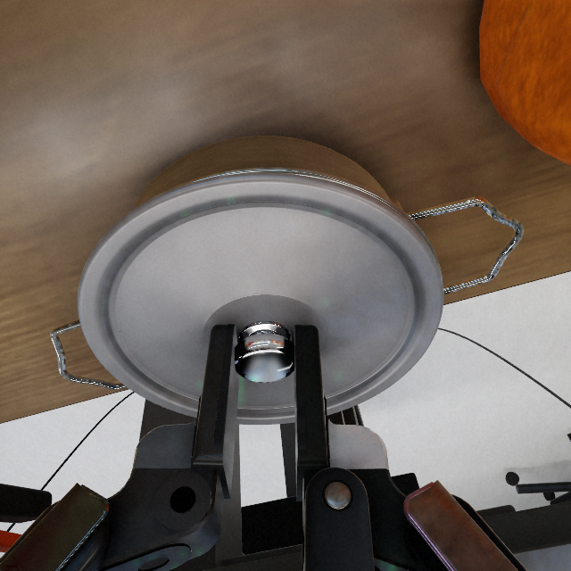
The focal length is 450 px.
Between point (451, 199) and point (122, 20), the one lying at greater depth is point (451, 199).
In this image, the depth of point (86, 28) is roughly 10.2cm.
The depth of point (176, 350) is 12.8cm.
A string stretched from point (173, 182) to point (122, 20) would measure 3.7cm.
